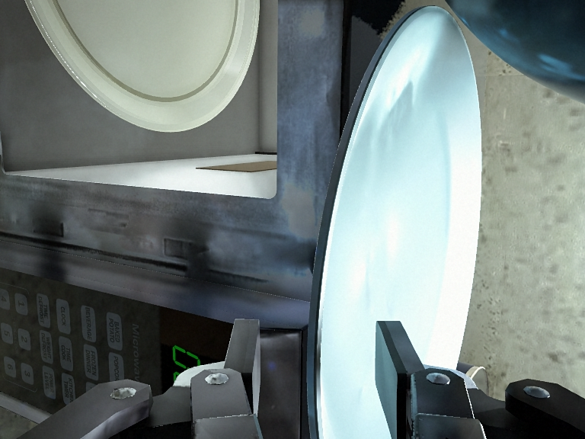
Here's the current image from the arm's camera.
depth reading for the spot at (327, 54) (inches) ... 7.7
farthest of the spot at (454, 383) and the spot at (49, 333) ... spot at (49, 333)
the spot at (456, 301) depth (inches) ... 13.2
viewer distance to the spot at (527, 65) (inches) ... 7.9
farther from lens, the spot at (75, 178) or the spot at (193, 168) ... spot at (193, 168)
